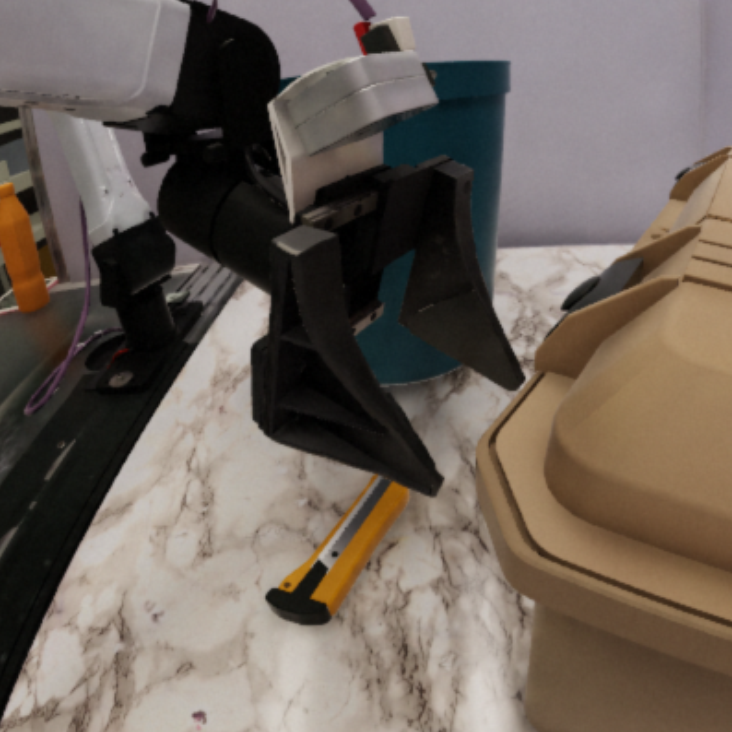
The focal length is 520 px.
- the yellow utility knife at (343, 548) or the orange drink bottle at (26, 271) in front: the yellow utility knife
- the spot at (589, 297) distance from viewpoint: 0.155 metres
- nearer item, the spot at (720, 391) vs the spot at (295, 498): the spot at (720, 391)
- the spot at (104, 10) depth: 0.161 metres
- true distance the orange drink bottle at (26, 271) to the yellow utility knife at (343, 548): 0.777 metres
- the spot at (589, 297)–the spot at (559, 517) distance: 0.078 metres
